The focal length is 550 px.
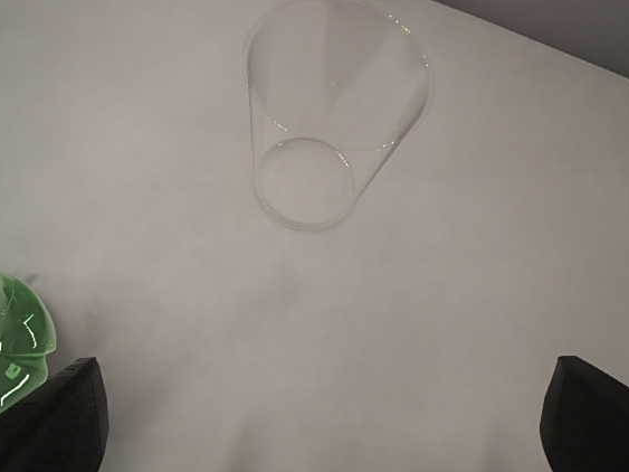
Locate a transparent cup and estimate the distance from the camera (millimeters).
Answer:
(321, 69), 256 millimeters

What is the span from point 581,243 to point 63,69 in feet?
0.991

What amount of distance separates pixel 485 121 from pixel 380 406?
181 millimetres

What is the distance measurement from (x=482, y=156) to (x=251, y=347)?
0.173m

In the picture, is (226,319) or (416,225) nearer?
(226,319)

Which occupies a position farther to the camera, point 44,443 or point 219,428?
point 219,428

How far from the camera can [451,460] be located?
0.821 ft

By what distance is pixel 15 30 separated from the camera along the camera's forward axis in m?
0.302

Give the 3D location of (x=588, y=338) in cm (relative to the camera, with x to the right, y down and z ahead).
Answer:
(14.1, 5.3, 28.4)

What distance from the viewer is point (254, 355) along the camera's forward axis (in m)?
0.254

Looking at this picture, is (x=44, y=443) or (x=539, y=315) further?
(x=539, y=315)

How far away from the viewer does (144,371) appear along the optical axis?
24.4 cm

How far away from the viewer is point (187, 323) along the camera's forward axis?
10.04 inches

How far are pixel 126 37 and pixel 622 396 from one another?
0.303m

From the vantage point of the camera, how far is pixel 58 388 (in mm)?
103

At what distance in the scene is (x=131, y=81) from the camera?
30.1 centimetres

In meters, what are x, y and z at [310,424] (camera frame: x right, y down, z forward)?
(-0.002, 0.084, 0.247)

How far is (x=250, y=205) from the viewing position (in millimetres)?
284
